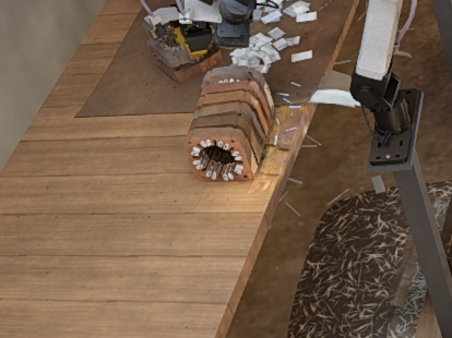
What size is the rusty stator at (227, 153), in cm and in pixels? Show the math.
True size: about 12.5 cm
Endpoints: (186, 155), (253, 153)
Size in the image = sqrt((253 - 186)^2 + (155 - 153)^2) = 67 px
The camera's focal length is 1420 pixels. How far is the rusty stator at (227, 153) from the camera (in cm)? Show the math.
Distance from the camera = focal length * true size / size in the image = 1420 * 12.5 / 67 = 264.9 cm
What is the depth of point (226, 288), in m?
2.42
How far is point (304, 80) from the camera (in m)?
2.83
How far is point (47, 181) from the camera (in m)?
2.81
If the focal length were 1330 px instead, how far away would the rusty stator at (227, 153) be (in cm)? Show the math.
Distance from the camera = focal length * true size / size in the image = 1330 * 12.5 / 67 = 248.1 cm
